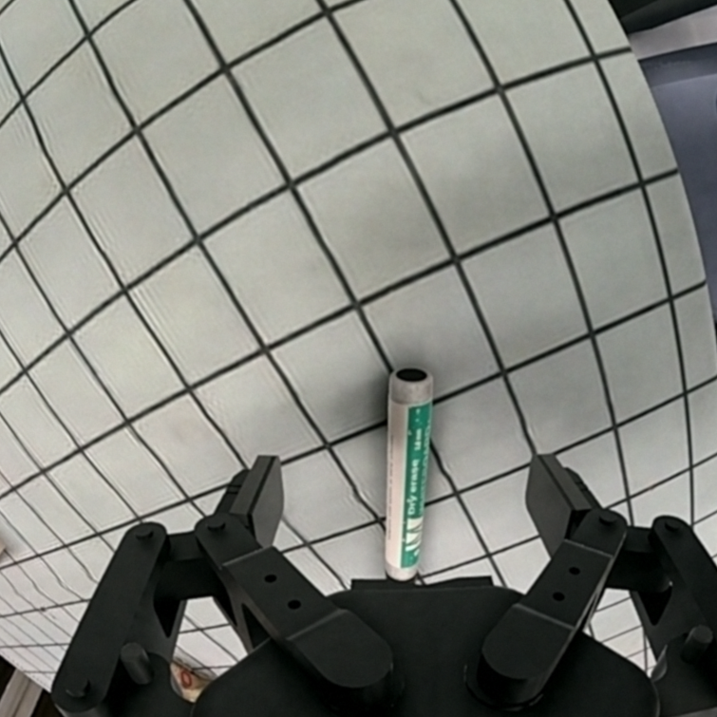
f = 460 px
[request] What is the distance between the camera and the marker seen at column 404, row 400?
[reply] 160 millimetres
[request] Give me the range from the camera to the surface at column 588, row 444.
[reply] 182 millimetres
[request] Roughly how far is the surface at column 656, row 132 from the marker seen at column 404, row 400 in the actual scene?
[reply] 138 millimetres
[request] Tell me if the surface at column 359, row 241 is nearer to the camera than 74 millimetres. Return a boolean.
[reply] false
